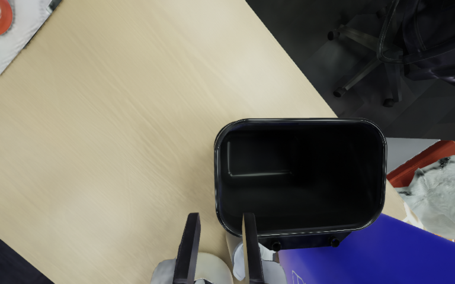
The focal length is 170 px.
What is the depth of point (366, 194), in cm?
20.3
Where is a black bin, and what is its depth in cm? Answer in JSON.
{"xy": [303, 173], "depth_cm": 33.1}
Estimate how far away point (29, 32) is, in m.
0.327
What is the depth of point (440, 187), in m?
0.531
